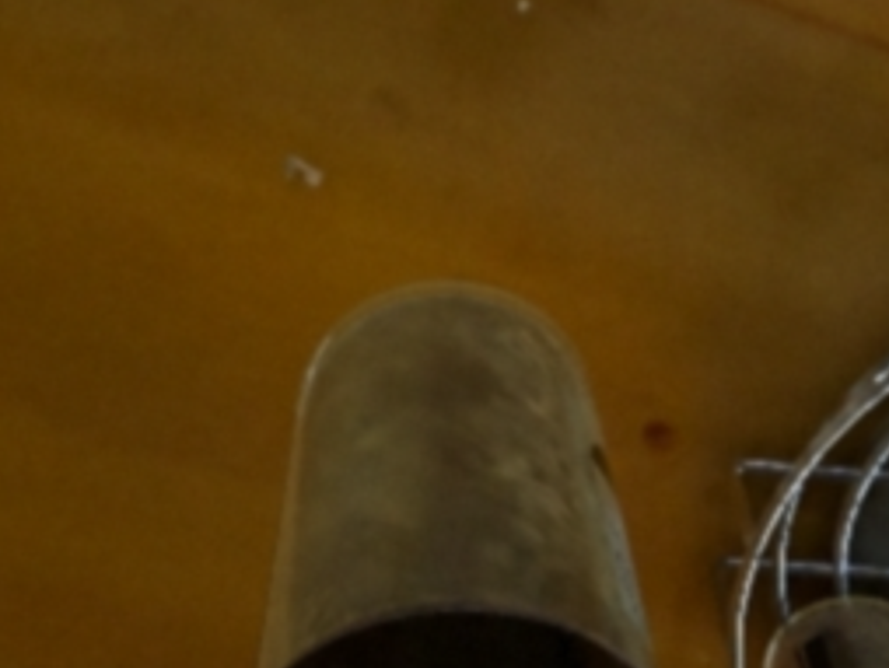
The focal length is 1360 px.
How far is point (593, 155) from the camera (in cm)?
31.0
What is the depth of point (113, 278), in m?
0.331
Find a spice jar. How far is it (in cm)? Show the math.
Location: (463, 449)
Edges: (284, 494), (615, 488)
Size in pixels = √((615 - 284)² + (494 - 488)²) = 331 px
Real size ≈ 3.9 cm
Distance from the camera = focal length · real size / size in pixels = 1360 · 3.9 / 331 = 16.0 cm
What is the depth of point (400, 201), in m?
0.318
